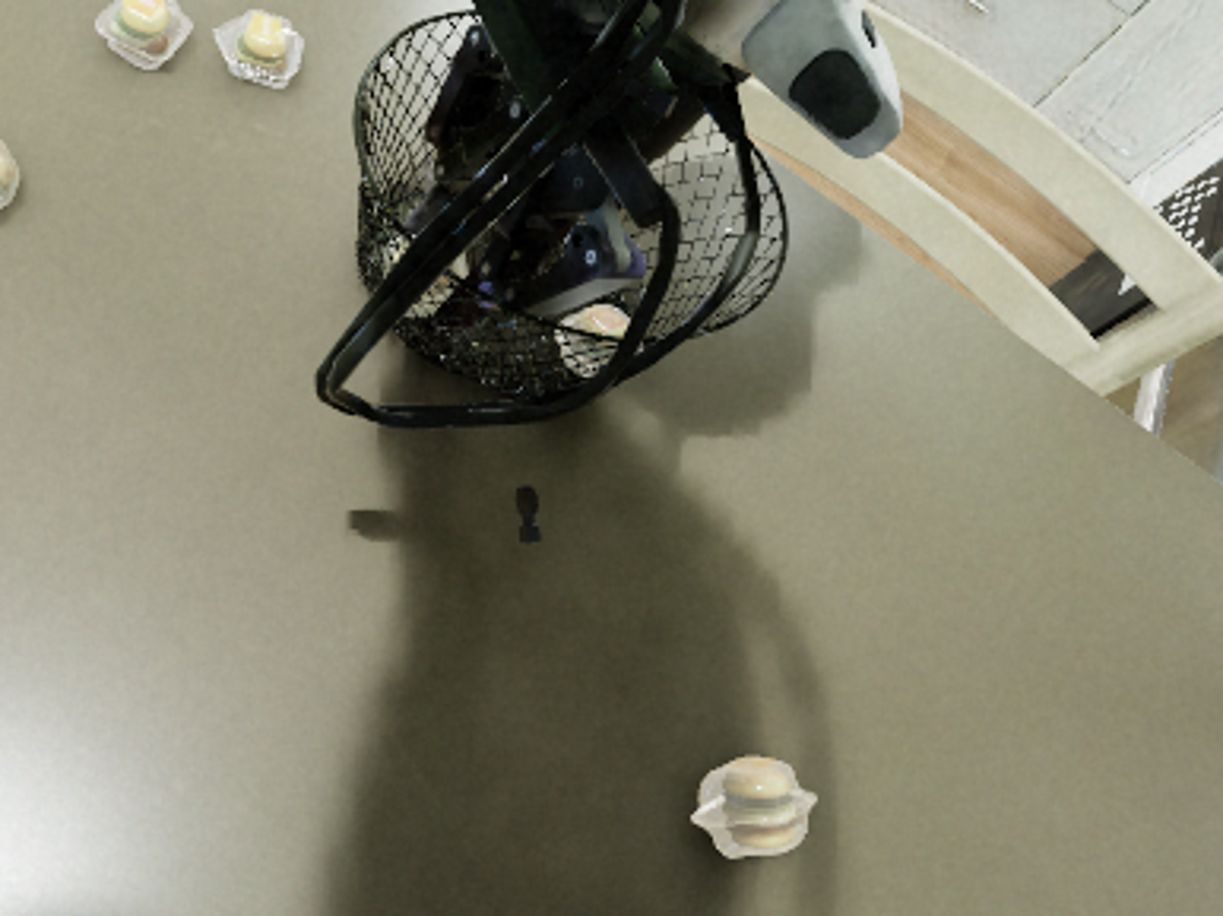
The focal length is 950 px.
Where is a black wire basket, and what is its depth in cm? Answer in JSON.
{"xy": [362, 106], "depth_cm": 39.4}
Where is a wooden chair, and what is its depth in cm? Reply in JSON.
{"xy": [1154, 255], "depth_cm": 70.1}
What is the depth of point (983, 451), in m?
0.541
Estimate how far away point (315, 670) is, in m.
0.368
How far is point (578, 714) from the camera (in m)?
0.390
